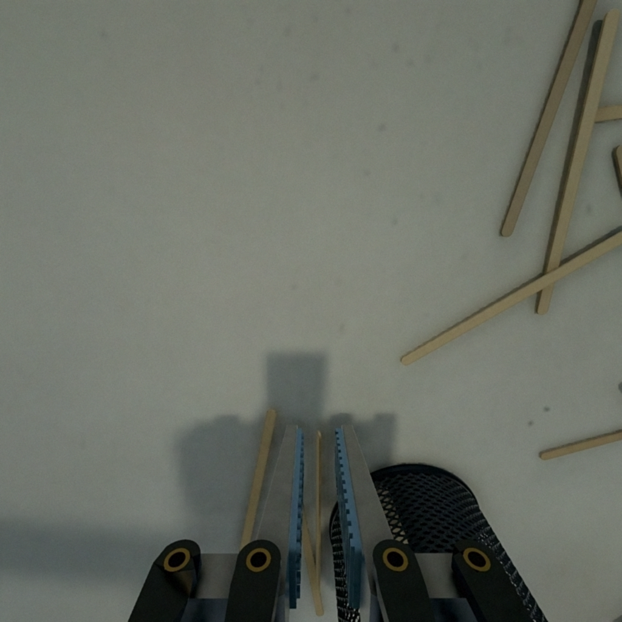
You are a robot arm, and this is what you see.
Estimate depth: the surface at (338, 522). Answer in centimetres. Approximately 17 centimetres.
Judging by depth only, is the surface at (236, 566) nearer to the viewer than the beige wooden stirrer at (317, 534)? yes
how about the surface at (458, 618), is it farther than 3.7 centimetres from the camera yes
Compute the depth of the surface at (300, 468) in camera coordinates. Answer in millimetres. Roughly 124 millimetres from the viewpoint.
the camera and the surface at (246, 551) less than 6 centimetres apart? no
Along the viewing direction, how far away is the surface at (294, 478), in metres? 0.12 metres.
